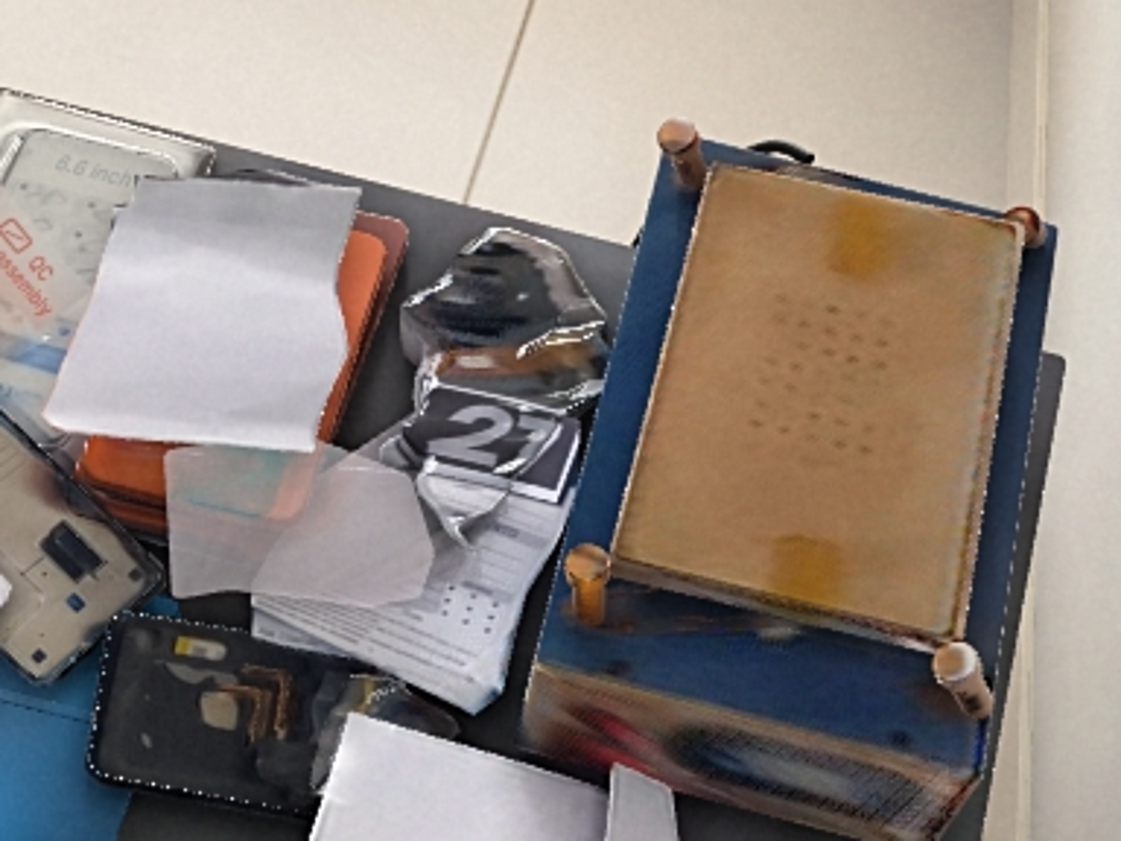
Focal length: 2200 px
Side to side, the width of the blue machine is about 16.8 centimetres.
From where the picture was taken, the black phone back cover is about 87.2 centimetres away.
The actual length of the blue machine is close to 25.5 centimetres.
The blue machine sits 79.7 centimetres from the camera.
